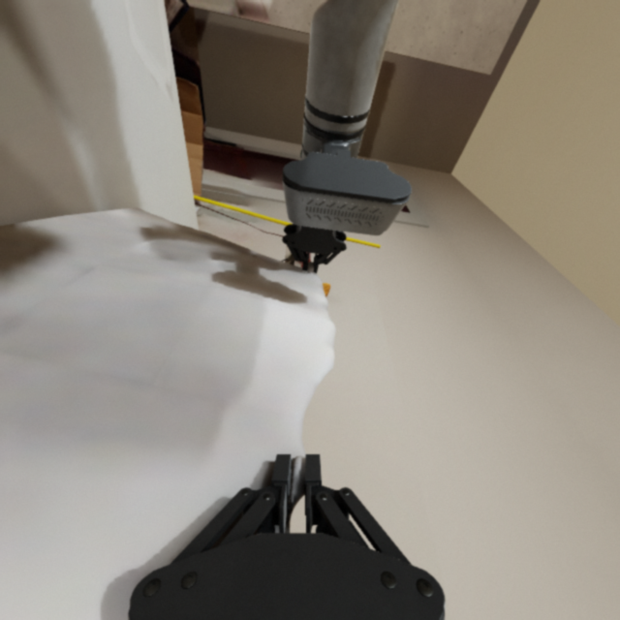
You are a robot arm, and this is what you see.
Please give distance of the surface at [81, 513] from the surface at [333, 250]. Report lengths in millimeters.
337 mm.
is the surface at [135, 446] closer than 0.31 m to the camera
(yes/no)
Yes.
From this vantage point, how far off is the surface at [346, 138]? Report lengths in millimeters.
226 mm.
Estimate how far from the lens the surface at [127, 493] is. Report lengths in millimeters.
122 mm.
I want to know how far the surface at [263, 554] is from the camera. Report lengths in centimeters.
8.5 cm.
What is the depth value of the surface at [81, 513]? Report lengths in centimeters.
11.2 cm.
